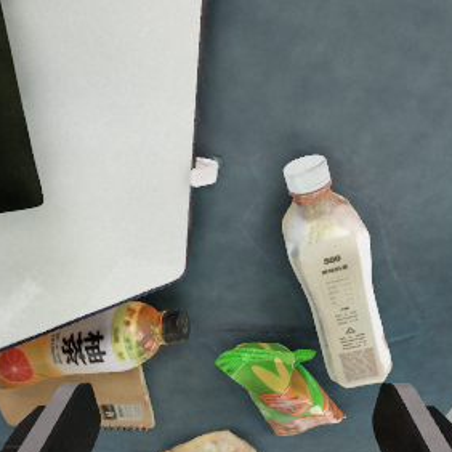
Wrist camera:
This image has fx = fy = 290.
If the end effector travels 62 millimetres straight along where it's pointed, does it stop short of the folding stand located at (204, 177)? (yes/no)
Yes.

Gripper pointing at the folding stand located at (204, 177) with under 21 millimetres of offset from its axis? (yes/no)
No.

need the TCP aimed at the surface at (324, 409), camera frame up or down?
Move down in the image.

